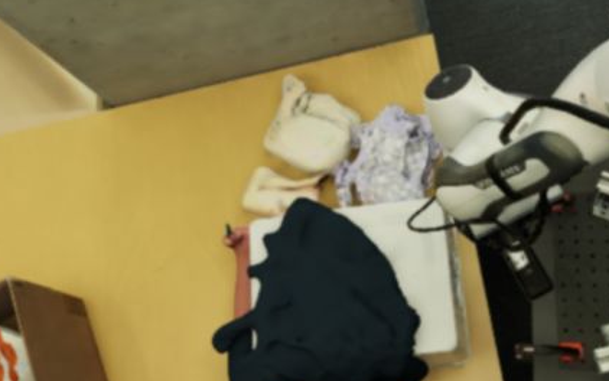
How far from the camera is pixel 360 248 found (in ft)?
4.337

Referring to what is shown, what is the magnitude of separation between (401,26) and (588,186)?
0.515 m

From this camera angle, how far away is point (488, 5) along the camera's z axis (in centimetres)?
237.6

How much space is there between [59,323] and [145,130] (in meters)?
0.476

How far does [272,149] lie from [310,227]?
250 millimetres

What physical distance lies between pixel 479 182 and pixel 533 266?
374 millimetres

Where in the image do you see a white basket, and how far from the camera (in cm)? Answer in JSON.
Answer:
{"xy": [426, 280], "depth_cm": 128.6}

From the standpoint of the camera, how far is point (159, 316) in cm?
157.0

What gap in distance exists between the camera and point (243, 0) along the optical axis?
1401mm

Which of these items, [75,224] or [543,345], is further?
[75,224]

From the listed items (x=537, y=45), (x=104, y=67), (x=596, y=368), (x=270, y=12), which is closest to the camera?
(x=596, y=368)

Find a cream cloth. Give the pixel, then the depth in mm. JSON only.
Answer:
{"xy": [323, 130], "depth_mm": 1498}

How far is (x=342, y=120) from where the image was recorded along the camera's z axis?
4.993 ft

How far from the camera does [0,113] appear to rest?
1.833 m

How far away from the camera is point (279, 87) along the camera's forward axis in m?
1.651

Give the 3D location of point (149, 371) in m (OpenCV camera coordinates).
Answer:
(-0.317, 0.371, 1.541)

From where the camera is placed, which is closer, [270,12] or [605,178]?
[605,178]

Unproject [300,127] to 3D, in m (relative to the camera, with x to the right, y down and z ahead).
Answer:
(-0.007, -0.128, 1.516)

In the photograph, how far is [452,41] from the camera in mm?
2373
